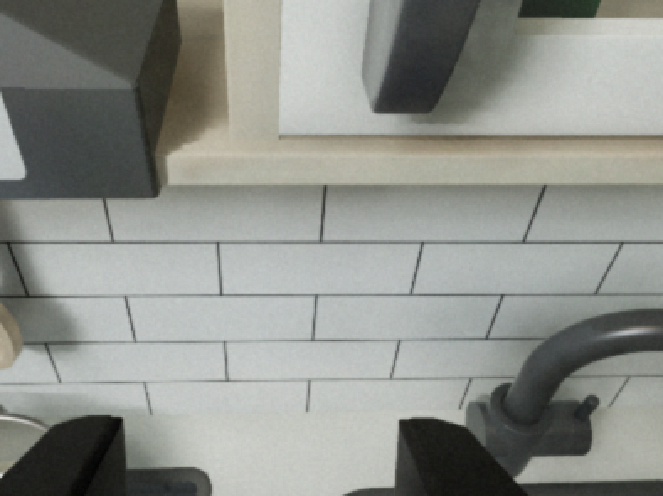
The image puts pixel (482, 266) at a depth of 31cm.
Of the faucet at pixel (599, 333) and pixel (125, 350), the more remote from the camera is pixel (125, 350).
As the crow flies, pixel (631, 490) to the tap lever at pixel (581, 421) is 5cm.
